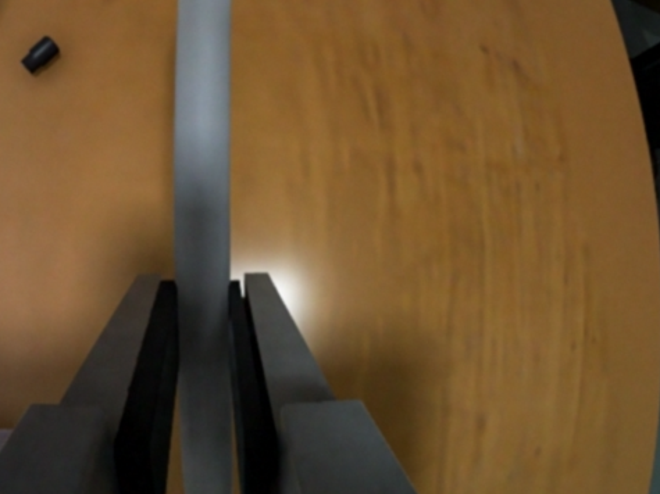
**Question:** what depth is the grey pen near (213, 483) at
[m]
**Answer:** roughly 0.074 m

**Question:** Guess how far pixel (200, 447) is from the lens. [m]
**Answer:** roughly 0.074 m

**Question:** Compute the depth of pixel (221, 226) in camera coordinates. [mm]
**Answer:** roughly 74 mm

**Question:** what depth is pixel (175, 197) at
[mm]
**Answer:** roughly 73 mm

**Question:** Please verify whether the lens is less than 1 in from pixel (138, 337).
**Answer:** nope

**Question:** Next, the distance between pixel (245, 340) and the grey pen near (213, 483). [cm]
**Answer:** roughly 3.5 cm

